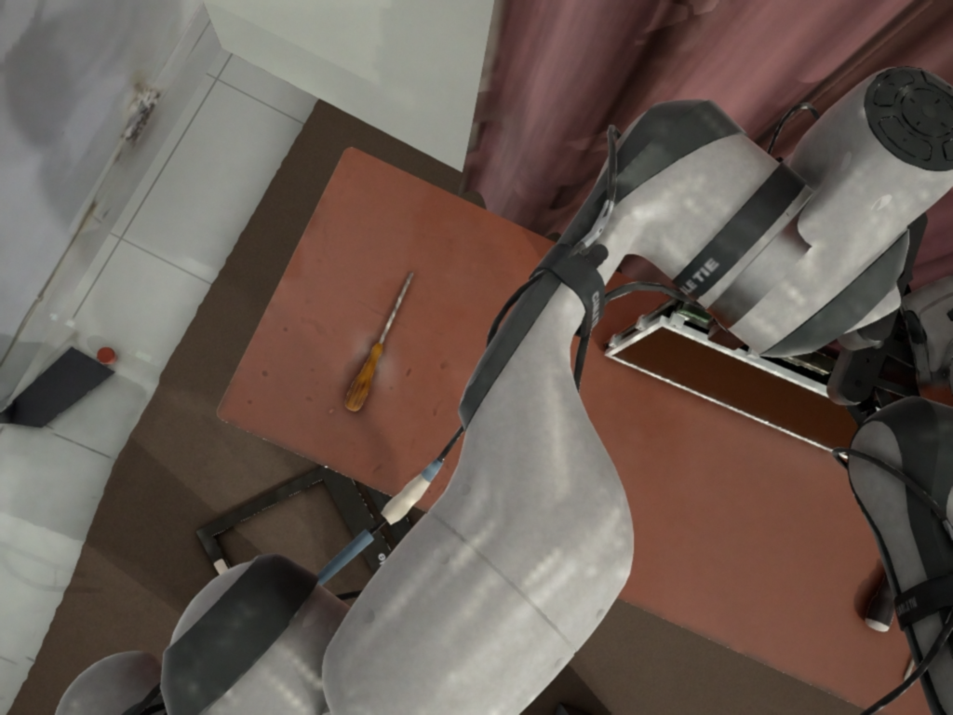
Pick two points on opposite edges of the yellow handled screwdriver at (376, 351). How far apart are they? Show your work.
True span: about 21.8 cm
Endpoints: (350, 409), (413, 271)
Span in pixels = sqrt((413 - 350)^2 + (409 - 271)^2) = 152 px
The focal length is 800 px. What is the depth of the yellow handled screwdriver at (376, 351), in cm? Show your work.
Depth = focal length * true span / span in pixels = 800 * 21.8 / 152 = 114.7 cm
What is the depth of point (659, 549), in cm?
114.1
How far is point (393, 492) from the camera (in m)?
1.111
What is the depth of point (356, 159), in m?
1.167
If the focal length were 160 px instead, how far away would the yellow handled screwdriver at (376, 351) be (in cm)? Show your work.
Depth = focal length * true span / span in pixels = 160 * 21.8 / 152 = 22.9 cm
